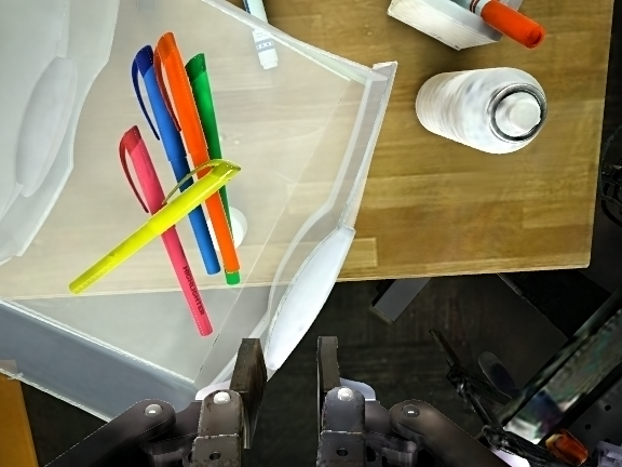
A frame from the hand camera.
the orange marker at (219, 218) range from camera ... 301 millimeters
point (475, 235) depth from viewpoint ... 469 millimeters
estimated depth of point (199, 397) ... 165 millimeters
line length the orange marker at (219, 218) to point (573, 190) ... 326 millimeters
point (430, 442) z distance from camera ... 137 millimeters
